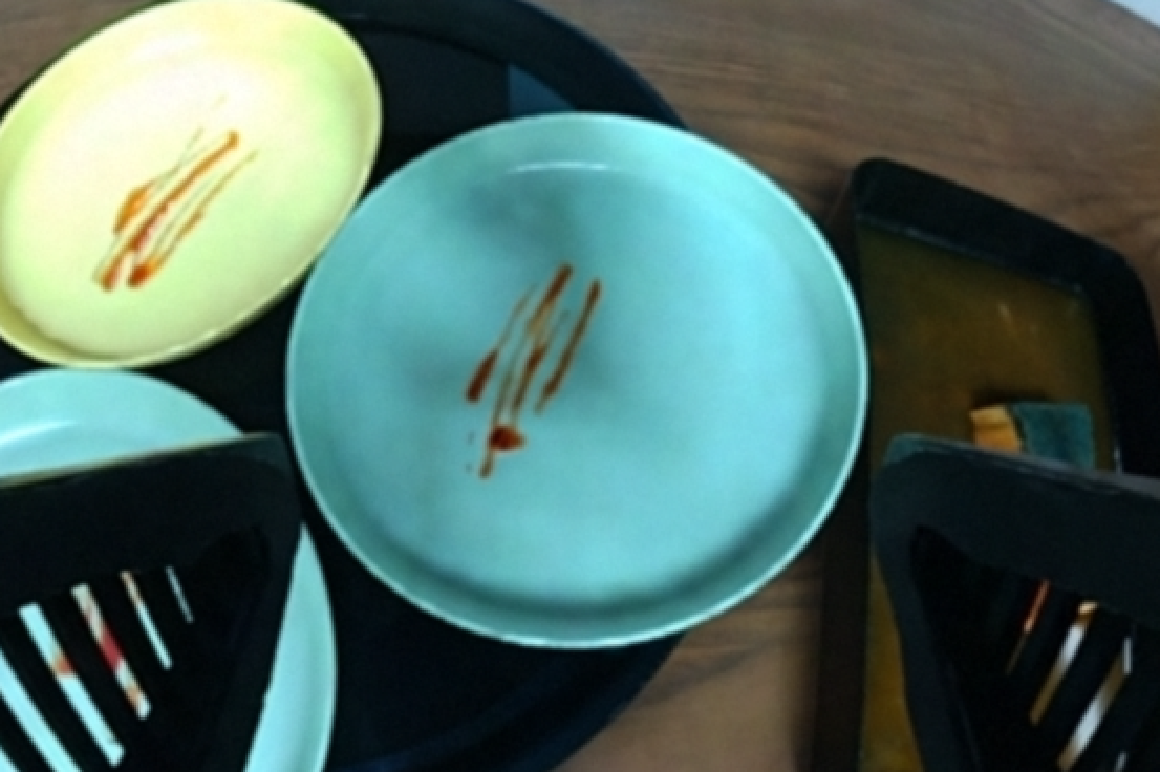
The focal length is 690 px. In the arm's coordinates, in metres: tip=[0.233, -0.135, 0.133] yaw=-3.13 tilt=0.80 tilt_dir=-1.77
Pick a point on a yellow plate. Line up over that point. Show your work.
Yellow plate: at (74, 217)
Going straight down, the gripper lands at: (512, 579)
Error right in the picture ~ -0.192 m
Error up in the picture ~ 0.125 m
Picture right, in the arm's axes = (cos(yaw), sin(yaw)) = (cos(-3.13), sin(-3.13)) = (-1.000, -0.012)
Picture up, in the arm's axes = (-sin(yaw), cos(yaw)) = (0.012, -1.000)
Move = error right * picture right + error up * picture up = -0.192 * (-1.000, -0.012) + 0.125 * (0.012, -1.000) = (0.194, -0.123) m
Target = tip + move = (0.233, -0.135) + (0.194, -0.123) = (0.427, -0.258) m
Length of the move = sqrt(0.194**2 + (-0.123)**2) = 0.230 m
Lined up before moving (within 0.02 m)? 0.230 >= 0.02, so no
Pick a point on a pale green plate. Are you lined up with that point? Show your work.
Pale green plate: at (519, 315)
Going straight down, the gripper lands at: (512, 579)
Error right in the picture ~ -0.001 m
Error up in the picture ~ 0.088 m
Picture right, in the arm's axes = (cos(yaw), sin(yaw)) = (cos(-3.13), sin(-3.13)) = (-1.000, -0.012)
Picture up, in the arm's axes = (-sin(yaw), cos(yaw)) = (0.012, -1.000)
Move = error right * picture right + error up * picture up = -0.001 * (-1.000, -0.012) + 0.088 * (0.012, -1.000) = (0.002, -0.088) m
Target = tip + move = (0.233, -0.135) + (0.002, -0.088) = (0.235, -0.223) m
Length of the move = sqrt(0.002**2 + (-0.088)**2) = 0.088 m
Lined up (within 0.02 m)? 0.088 >= 0.02, so no
